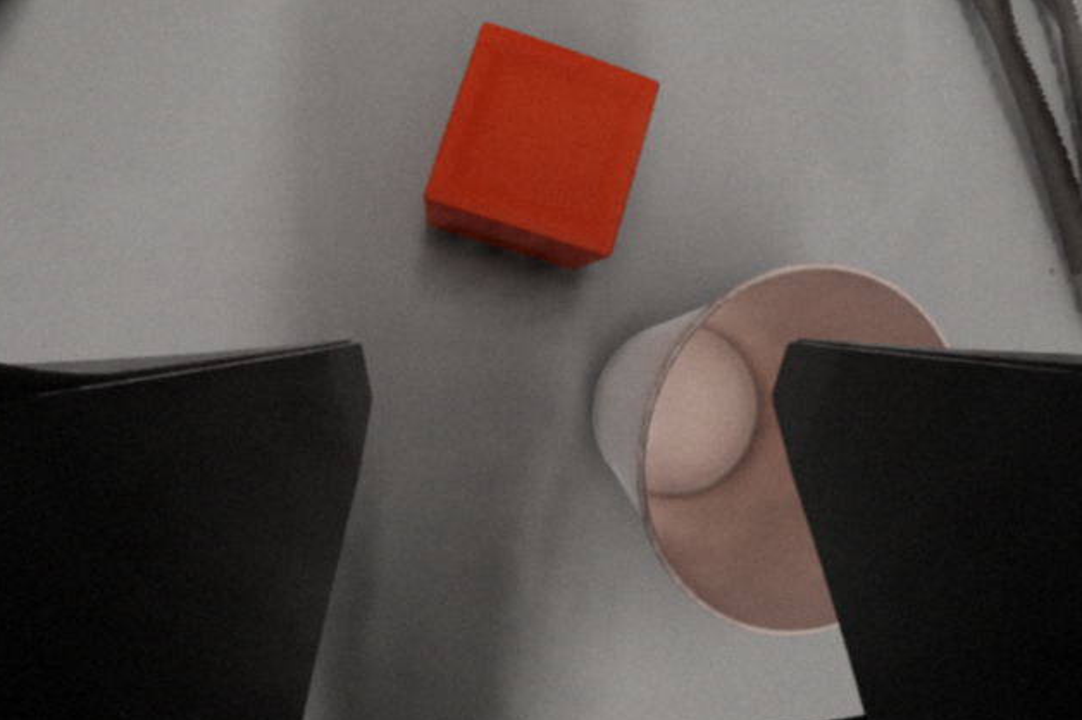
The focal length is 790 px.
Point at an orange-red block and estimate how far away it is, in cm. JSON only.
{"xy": [514, 154], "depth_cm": 21.5}
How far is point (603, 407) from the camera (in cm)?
23.6
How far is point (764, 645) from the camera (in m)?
0.269
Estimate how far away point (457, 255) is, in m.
0.265
